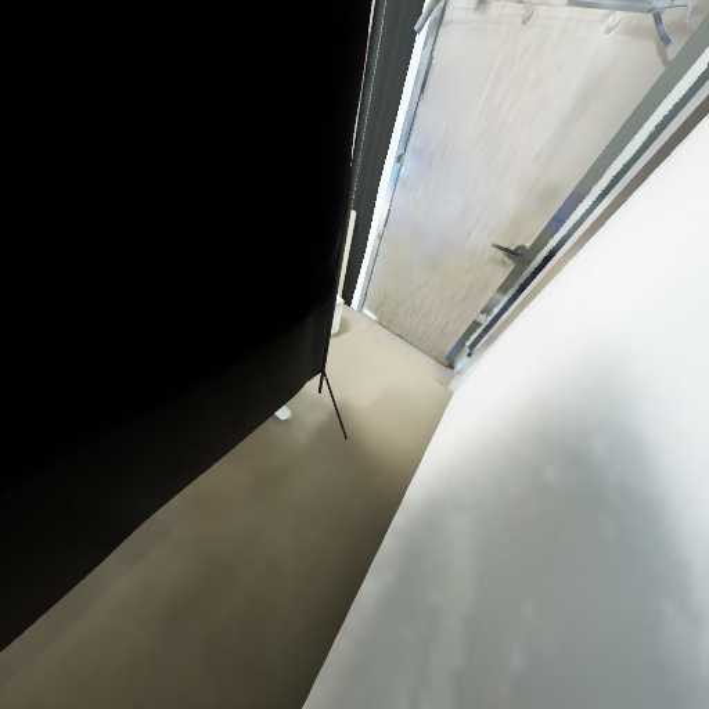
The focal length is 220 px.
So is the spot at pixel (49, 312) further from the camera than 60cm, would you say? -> No
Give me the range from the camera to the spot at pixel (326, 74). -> About 40.5cm
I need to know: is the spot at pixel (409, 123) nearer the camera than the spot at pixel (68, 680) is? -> No
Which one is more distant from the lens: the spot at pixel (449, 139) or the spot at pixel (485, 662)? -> The spot at pixel (449, 139)
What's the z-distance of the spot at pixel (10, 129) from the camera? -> About 19.8cm
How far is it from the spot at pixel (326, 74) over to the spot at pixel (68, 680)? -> About 170.8cm
